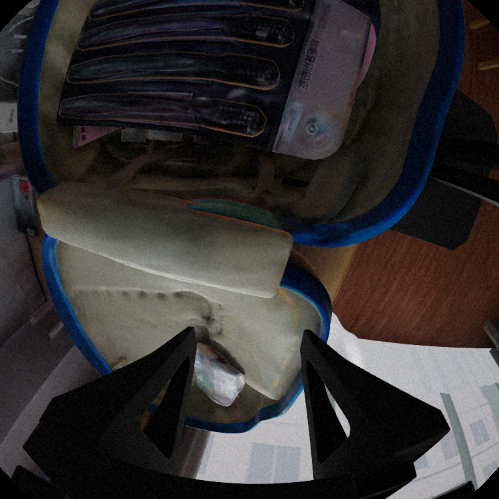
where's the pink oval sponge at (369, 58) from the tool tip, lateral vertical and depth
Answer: right: 7.7 cm, up: 15.9 cm, forward: 5.5 cm
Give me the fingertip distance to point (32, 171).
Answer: 21.2 cm
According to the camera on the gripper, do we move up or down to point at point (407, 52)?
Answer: up
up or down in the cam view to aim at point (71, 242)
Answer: up
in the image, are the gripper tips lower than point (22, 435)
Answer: no
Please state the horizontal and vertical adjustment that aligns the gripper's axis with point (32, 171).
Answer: left: 18.2 cm, up: 9.5 cm
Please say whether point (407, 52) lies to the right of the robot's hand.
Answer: yes
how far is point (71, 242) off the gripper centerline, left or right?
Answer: left: 13.2 cm
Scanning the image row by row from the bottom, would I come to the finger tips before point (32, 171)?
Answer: yes
